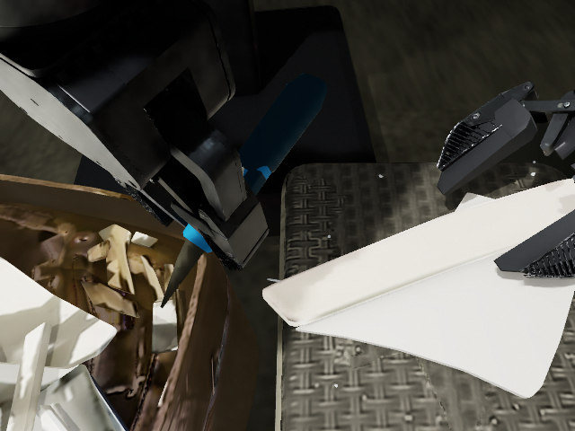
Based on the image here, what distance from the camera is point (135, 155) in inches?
4.60

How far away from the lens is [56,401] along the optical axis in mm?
276

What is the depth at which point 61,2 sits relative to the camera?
0.091m

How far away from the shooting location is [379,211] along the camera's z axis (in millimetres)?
370

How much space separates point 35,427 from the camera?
10.75 inches

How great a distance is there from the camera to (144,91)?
0.355 ft

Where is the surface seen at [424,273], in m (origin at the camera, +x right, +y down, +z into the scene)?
(0.115, 0.049, 0.310)

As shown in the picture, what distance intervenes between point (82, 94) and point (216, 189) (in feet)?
0.184

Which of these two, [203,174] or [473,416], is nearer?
[203,174]

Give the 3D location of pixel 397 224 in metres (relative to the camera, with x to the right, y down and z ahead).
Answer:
(0.108, 0.008, 0.362)

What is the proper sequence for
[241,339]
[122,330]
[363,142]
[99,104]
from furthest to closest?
[363,142] > [241,339] > [122,330] > [99,104]

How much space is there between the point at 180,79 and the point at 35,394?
0.275m

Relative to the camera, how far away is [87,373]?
0.289 meters

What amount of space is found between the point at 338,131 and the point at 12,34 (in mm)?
638

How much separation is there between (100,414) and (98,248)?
0.217 meters

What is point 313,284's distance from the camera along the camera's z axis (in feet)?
1.010

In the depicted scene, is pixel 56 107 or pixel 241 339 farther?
pixel 241 339

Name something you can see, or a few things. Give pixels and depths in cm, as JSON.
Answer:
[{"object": "cardboard scrap", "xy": [111, 299], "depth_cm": 40.8}, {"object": "blue utility knife", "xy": [278, 119], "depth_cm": 26.4}, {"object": "white foam bar", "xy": [469, 239], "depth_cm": 32.7}]
